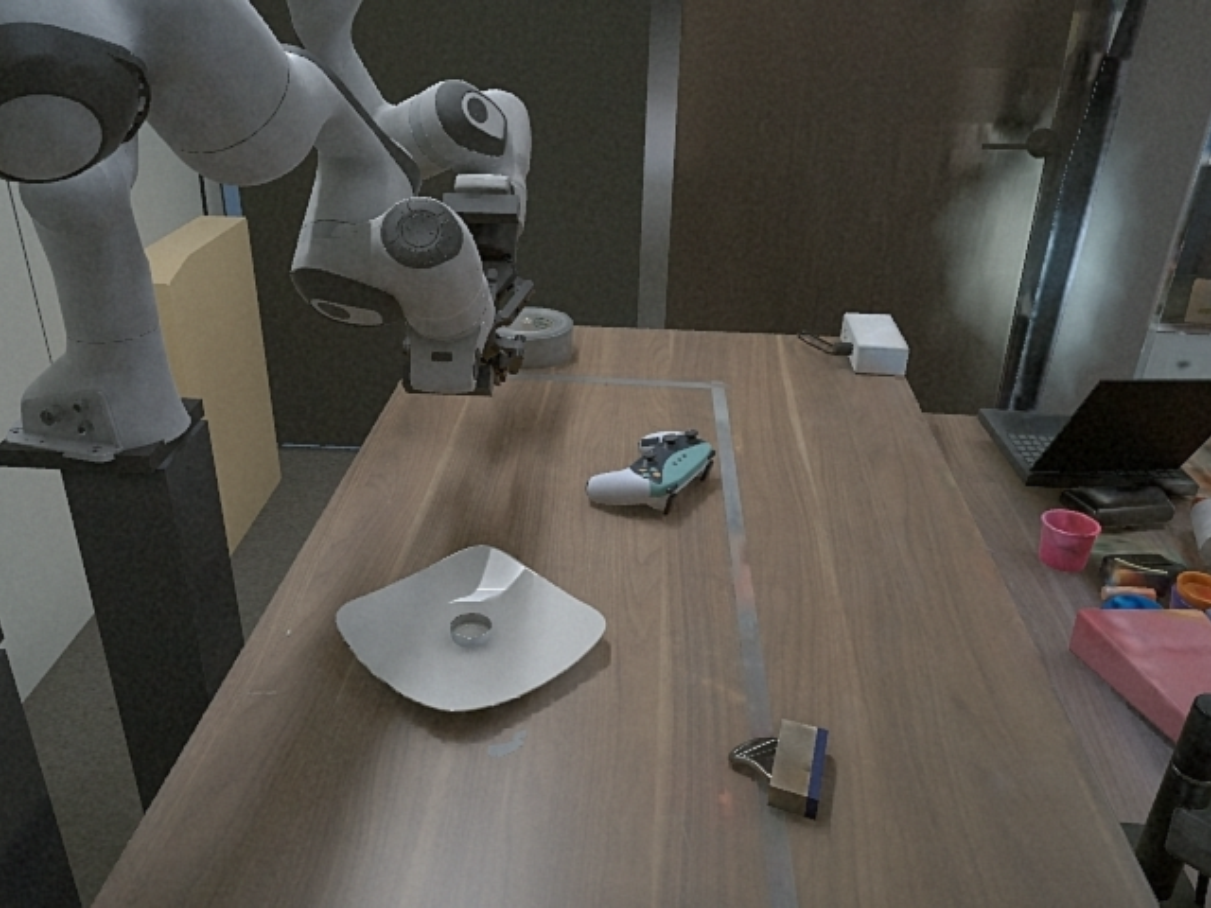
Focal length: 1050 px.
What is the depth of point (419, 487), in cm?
126.2
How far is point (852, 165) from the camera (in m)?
2.681
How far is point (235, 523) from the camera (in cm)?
274.5
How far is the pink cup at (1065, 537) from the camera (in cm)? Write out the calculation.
True size ≈ 8.0 cm
Opposite edges: (1055, 569), (1074, 512)
Size in pixels = √((1074 − 1055)² + (569 − 512)²) = 60 px
Depth = focal length × true size / size in pixels = 1050 × 8.0 / 60 = 140.0 cm
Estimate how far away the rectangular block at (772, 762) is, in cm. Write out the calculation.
True size ≈ 7.4 cm
Opposite edges: (730, 752), (822, 775)
Size in pixels = √((822 − 730)² + (775 − 752)²) = 95 px
Depth = focal length × true size / size in pixels = 1050 × 7.4 / 95 = 81.8 cm
